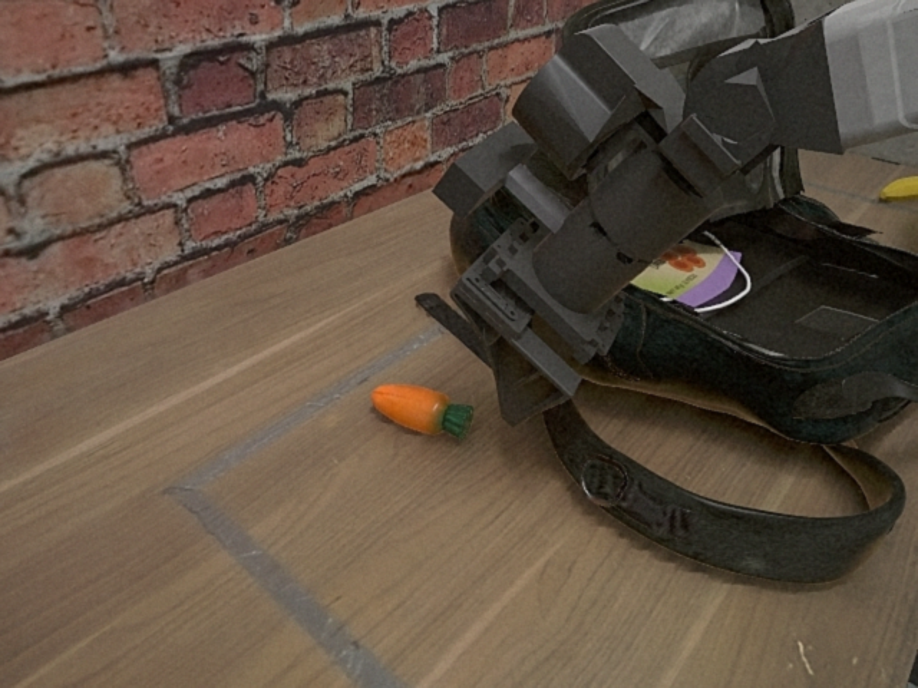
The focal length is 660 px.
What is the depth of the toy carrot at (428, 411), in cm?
57.8
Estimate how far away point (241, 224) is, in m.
0.774
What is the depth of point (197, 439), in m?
0.550
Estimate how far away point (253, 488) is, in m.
0.509
